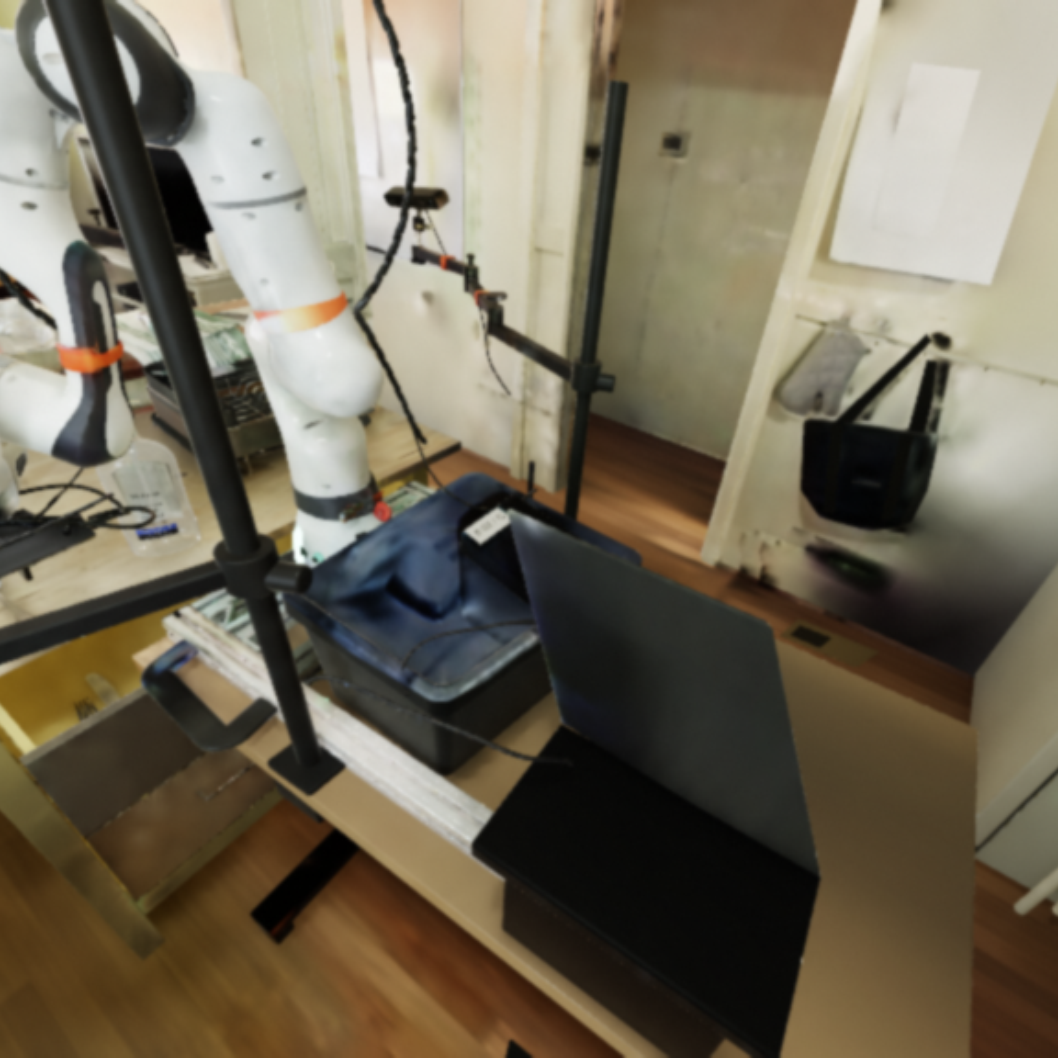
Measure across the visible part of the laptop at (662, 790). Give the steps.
Actual span ≈ 25.6 cm
Edge pixels: (521, 776), (806, 806)
Span in pixels = sqrt((806 - 521)^2 + (806 - 776)^2) = 287 px
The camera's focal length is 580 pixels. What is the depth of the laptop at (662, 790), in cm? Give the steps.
Depth = focal length * actual span / span in pixels = 580 * 25.6 / 287 = 51.7 cm
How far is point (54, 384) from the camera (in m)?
0.667
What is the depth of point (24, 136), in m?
0.532
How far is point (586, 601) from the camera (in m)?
0.502
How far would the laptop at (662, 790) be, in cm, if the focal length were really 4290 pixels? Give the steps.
Depth = focal length * actual span / span in pixels = 4290 * 25.6 / 287 = 382.7 cm
